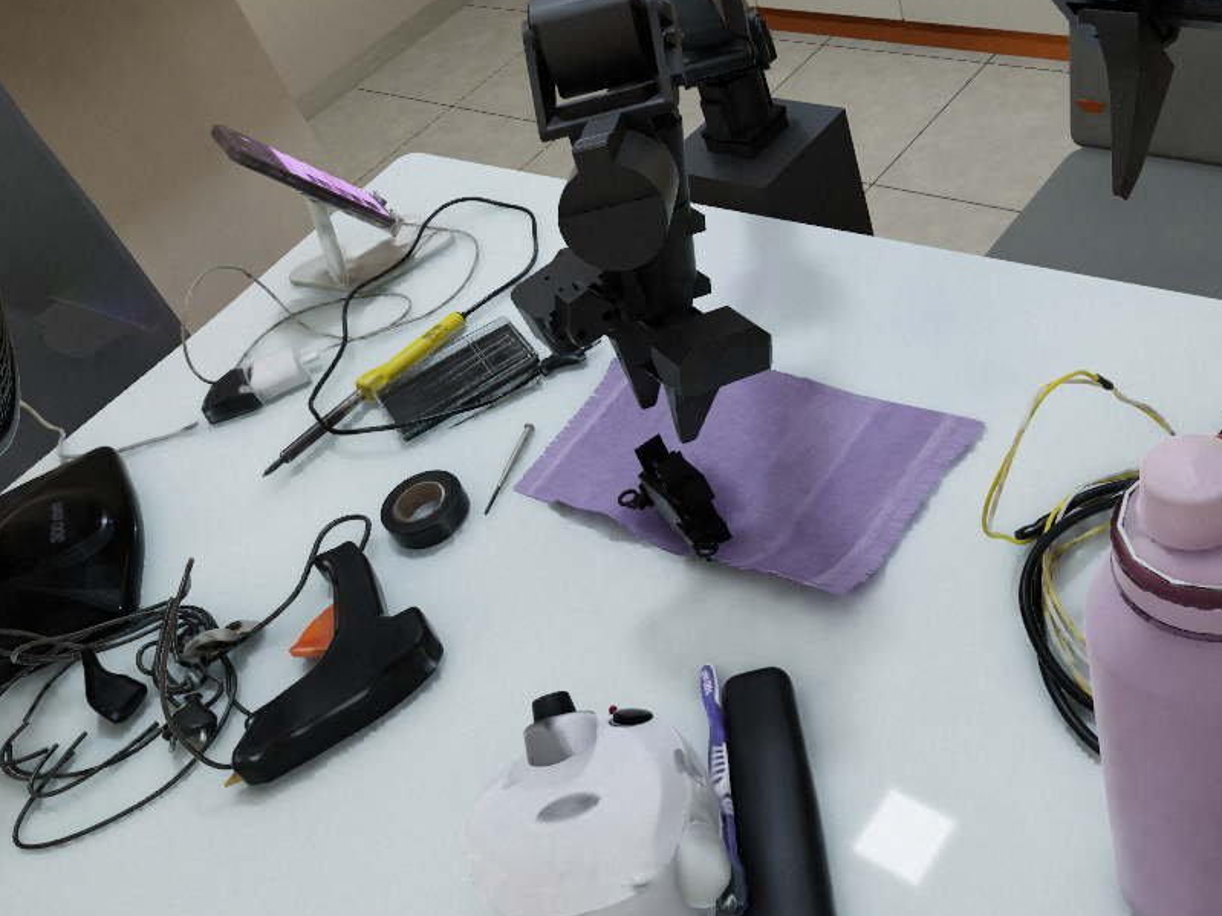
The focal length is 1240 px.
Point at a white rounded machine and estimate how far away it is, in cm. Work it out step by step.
Location: (592, 866)
Opposite edges: (466, 869), (714, 786)
Apparent span = sqrt((714 - 466)^2 + (869 - 786)^2) = 262 px
True span: about 13.3 cm
Distance from the camera = focal length * true span / apparent span = 1240 * 13.3 / 262 = 62.9 cm
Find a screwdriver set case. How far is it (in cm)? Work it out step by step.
Location: (462, 366)
Opposite edges: (387, 416), (525, 338)
Apparent span = sqrt((525 - 387)^2 + (416 - 338)^2) = 159 px
True span: about 13.3 cm
Distance from the camera = focal length * true span / apparent span = 1240 * 13.3 / 159 = 103.7 cm
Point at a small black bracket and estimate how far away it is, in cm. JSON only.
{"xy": [672, 474], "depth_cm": 81.9}
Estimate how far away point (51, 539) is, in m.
0.993
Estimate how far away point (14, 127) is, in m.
1.434
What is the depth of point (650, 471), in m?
0.845
